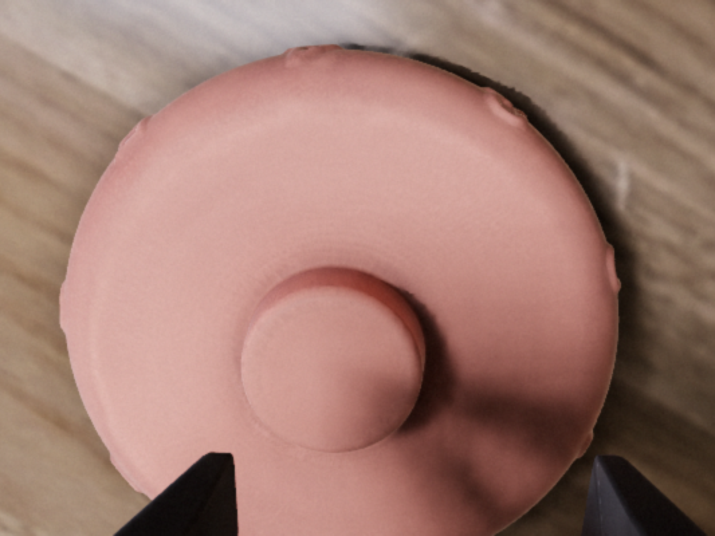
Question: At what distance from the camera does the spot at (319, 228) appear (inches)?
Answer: 5.8 inches

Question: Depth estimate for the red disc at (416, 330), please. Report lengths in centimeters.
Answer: 14.5 centimeters

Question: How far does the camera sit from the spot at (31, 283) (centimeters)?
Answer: 17.1 centimeters

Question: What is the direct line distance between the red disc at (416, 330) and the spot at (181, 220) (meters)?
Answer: 0.037 meters

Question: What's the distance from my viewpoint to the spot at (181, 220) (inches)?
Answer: 5.8 inches

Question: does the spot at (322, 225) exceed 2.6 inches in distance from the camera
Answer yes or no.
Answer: yes

